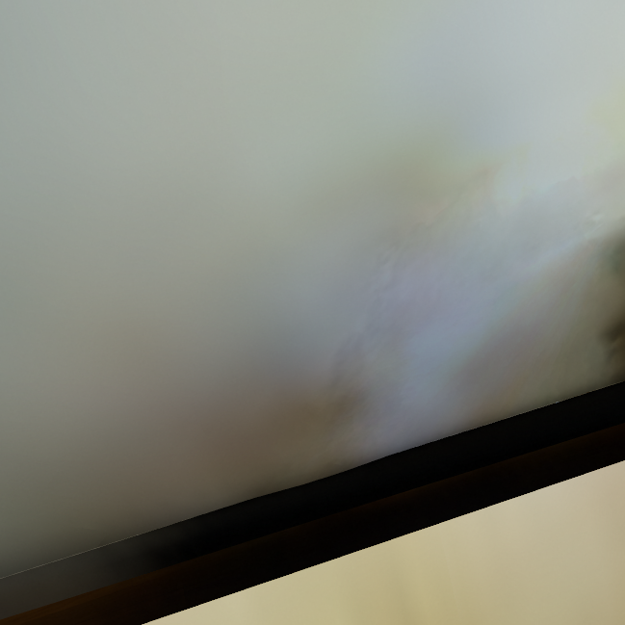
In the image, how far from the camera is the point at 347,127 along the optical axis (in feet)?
5.425

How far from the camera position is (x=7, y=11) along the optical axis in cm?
135.9

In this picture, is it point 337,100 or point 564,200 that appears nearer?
point 337,100

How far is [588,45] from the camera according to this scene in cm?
165.9

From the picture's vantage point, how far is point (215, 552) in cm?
246.3

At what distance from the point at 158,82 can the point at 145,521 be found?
1.274m

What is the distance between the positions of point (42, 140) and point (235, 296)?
544 millimetres

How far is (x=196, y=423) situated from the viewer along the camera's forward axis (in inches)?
82.86

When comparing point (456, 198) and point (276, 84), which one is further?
point (456, 198)

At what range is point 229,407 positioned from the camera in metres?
2.095

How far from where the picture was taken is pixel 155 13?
1.420 m

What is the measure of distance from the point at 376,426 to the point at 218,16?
118.5 centimetres

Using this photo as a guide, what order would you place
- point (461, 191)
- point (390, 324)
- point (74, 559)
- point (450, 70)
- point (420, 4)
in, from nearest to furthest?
point (420, 4)
point (450, 70)
point (461, 191)
point (390, 324)
point (74, 559)

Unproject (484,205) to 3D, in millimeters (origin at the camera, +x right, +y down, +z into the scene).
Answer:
(366, -228, 1860)

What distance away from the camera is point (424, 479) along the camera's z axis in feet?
8.059

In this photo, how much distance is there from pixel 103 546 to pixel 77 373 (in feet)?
2.172

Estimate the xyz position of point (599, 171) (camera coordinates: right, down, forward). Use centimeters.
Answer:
(60.9, -30.0, 187.0)

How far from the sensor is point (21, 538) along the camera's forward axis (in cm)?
224.6

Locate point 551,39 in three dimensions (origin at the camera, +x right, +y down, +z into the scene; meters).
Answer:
(0.446, -0.512, 1.630)

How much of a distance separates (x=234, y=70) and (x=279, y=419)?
0.949 m

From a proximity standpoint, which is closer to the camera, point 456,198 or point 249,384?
point 456,198

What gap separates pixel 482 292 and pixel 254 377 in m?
0.567

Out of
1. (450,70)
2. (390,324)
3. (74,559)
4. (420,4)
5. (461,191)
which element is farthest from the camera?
(74,559)
